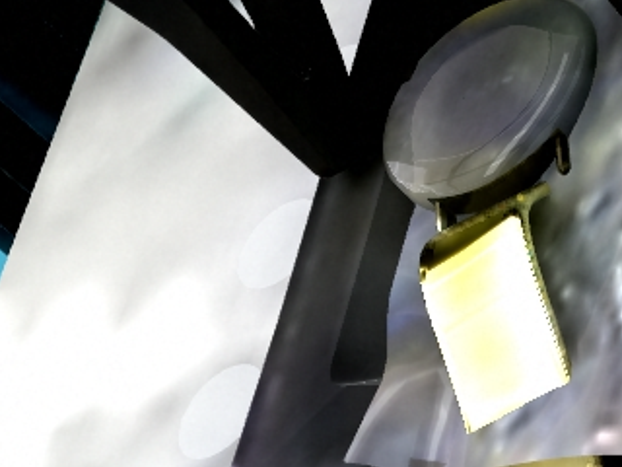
Q: Distance of pixel (69, 255) from the lens? (Unit: inches) Reply in plain English.
A: I'd say 31.1 inches.
Q: please estimate depth for pixel (80, 72)
(Unit: inches) Reply in plain English.
A: It's about 32.8 inches away.
Q: From the camera, how far is pixel (53, 59)? (Unit: inches) Reply in plain English.
A: That's 48.8 inches.
Q: How much deeper does pixel (257, 189) sit in the image than pixel (300, 53)? (Unit: inches) Reply in plain English.
A: 9.7 inches, approximately.
Q: From the camera, how far is pixel (41, 323)? (Unit: inches) Reply in plain English.
A: The depth is 30.7 inches.
